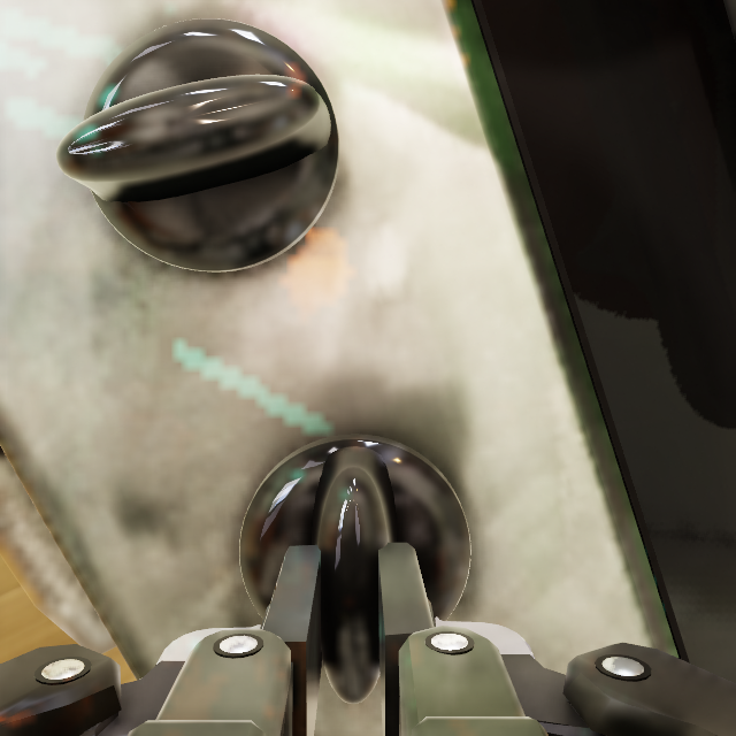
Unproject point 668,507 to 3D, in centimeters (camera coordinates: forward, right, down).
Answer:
(17.0, 6.7, 3.1)

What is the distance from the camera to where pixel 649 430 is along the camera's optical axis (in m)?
0.169

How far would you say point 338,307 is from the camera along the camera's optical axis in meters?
0.150

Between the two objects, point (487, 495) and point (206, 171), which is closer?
point (206, 171)

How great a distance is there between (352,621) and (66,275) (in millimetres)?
86

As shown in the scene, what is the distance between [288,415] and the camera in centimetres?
15.2

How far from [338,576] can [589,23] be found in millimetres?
130

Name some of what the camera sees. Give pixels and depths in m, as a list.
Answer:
- stove knob (228, 154): 0.122 m

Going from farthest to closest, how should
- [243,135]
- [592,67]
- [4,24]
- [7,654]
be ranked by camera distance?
[7,654] > [592,67] > [4,24] > [243,135]

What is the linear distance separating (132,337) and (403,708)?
3.80 inches

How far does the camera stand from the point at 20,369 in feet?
0.496

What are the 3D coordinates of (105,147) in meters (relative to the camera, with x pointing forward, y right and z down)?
(0.118, -0.041, -0.034)

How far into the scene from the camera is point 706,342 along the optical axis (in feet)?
0.590

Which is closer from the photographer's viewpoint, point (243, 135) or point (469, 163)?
point (243, 135)

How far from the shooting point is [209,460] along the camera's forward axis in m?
0.153

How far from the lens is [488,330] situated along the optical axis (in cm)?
15.0

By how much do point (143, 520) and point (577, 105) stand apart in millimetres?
127

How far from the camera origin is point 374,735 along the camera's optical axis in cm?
16.0
